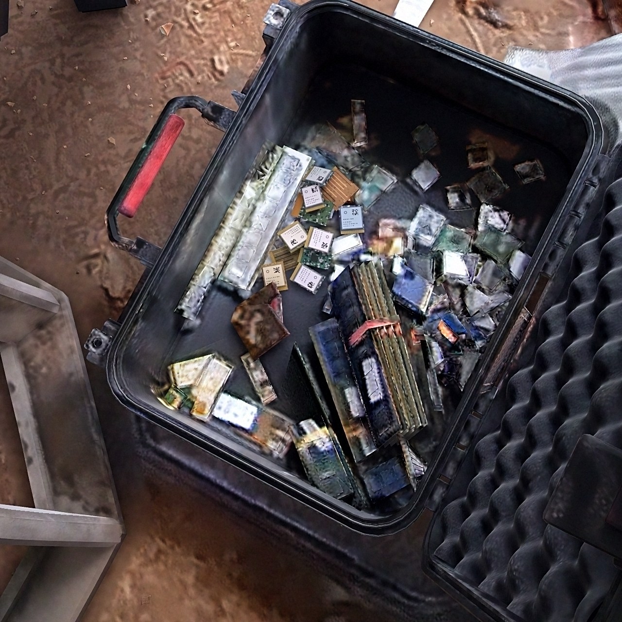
- Where along the depth axis is pixel (15, 315), counting from the camera? [centimeters] Answer in JSON.
- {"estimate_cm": 79.0}
- Along the viewing direction, how far away is the blurry squarish fragment seen at (387, 248)? [centimeters] Answer in JSON.
- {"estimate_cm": 83.7}
- Is the tapered stand seen at (31, 331) farther from the camera than pixel (448, 571)? Answer in JSON.
- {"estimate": true}
- Say which is nearer to the lens: pixel (511, 515) or the pale memory stick seen at (266, 184). Answer in JSON.
- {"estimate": "pixel (511, 515)"}
- Is pixel (71, 403) less than 50 centimeters away from where the picture was taken? Answer in JSON.
- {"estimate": false}
